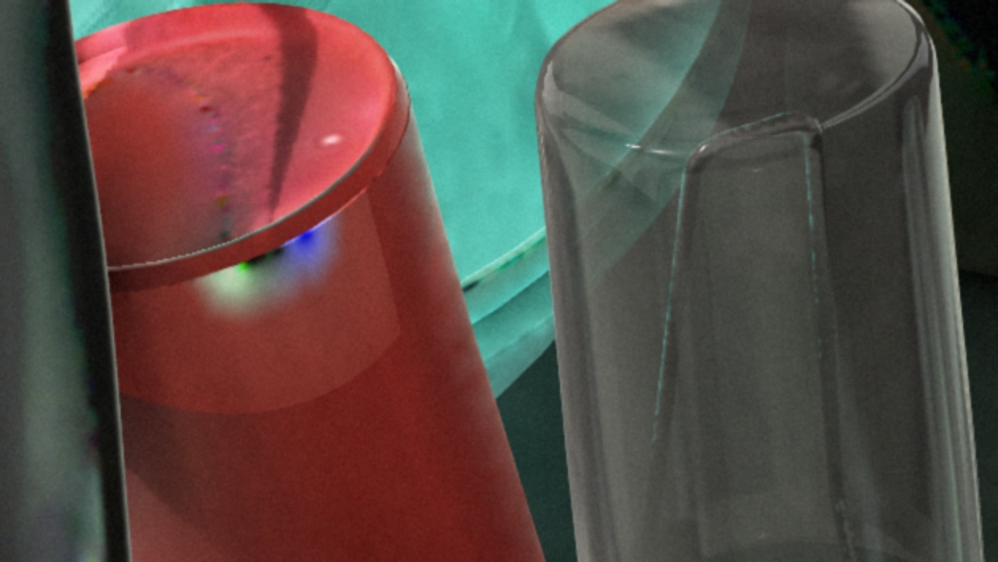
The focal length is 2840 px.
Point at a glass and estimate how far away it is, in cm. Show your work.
Position in the image: (724, 438)
Edges: (561, 399), (966, 361)
Apparent size = sqrt((966 - 561)**2 + (399 - 361)**2) = 407 px
True size ~ 5.2 cm
Depth = focal length * true size / apparent size = 2840 * 5.2 / 407 = 36.3 cm
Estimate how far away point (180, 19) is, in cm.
36.0
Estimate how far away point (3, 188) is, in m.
0.303
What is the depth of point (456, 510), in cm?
34.9
